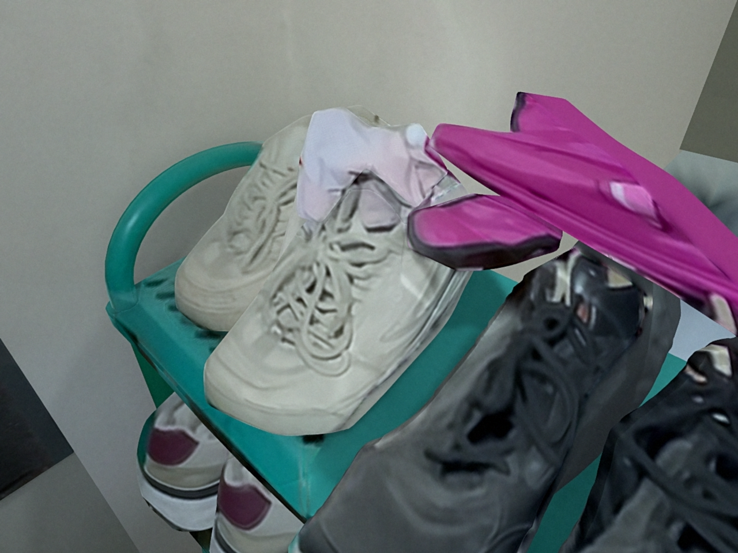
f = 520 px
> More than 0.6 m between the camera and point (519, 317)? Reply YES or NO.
NO
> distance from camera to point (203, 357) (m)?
0.405 m
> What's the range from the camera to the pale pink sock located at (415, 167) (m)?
0.339 m
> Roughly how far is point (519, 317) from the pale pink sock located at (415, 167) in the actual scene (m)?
0.129 m
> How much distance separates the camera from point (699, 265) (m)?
0.239 m
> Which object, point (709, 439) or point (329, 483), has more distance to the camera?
point (329, 483)
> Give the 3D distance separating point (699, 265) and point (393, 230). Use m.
0.162 m
